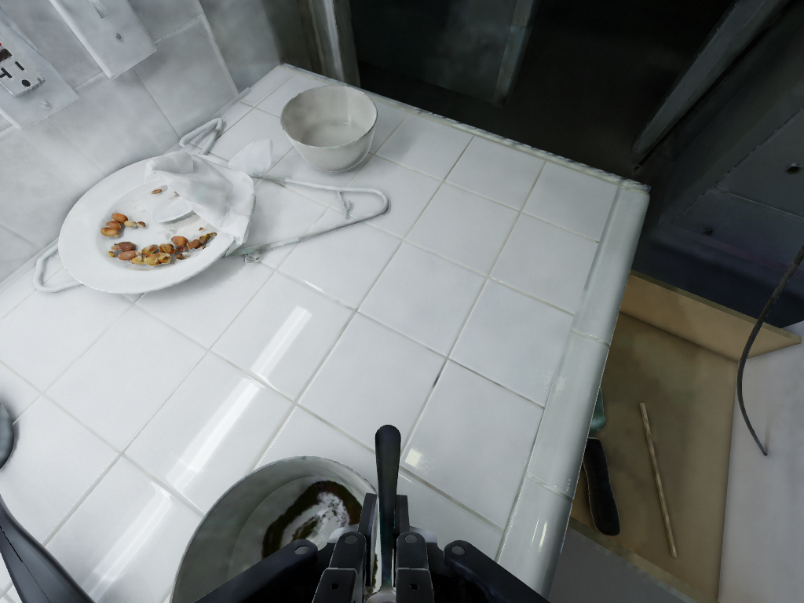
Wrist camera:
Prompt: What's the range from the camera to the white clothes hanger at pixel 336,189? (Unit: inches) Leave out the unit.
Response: 16.8

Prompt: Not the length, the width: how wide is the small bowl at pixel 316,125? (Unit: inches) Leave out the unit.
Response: 4.9

